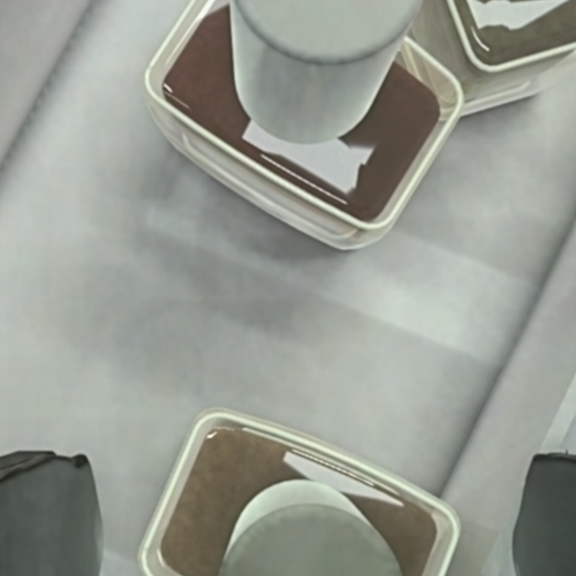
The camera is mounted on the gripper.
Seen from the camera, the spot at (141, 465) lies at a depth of 13.5 centimeters.
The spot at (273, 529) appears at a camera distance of 7.4 centimeters.
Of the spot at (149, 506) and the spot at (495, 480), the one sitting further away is the spot at (149, 506).
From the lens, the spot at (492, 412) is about 13.1 centimeters away.
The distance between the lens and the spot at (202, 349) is 13.6 centimeters.
